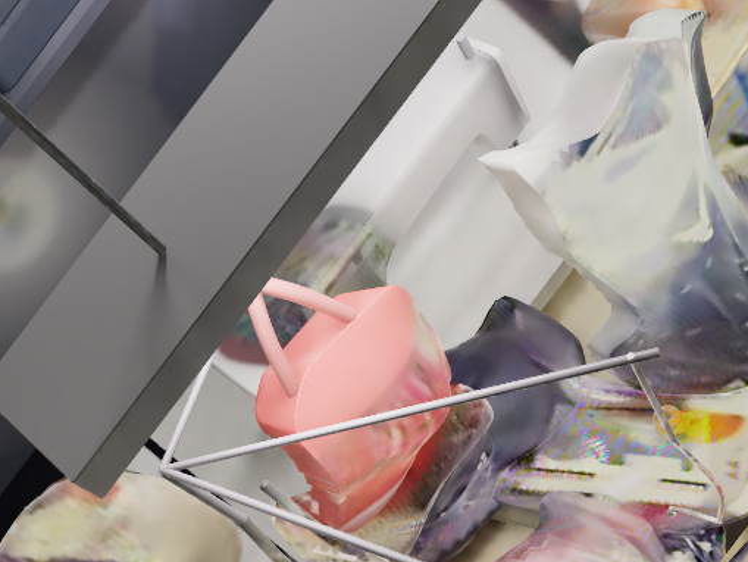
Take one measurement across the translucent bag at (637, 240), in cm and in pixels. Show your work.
Real span: about 45.5 cm
Opposite edges: (582, 51), (683, 394)
Apparent span = sqrt((683 - 582)^2 + (394 - 51)^2) = 358 px
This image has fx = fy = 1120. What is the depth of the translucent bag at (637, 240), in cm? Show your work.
Distance = focal length * real span / apparent span = 1120 * 45.5 / 358 = 142.3 cm
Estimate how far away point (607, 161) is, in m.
1.271
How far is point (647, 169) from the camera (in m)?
1.301
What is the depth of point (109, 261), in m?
0.841
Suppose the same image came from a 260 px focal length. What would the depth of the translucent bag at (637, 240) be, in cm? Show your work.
Distance = focal length * real span / apparent span = 260 * 45.5 / 358 = 33.0 cm
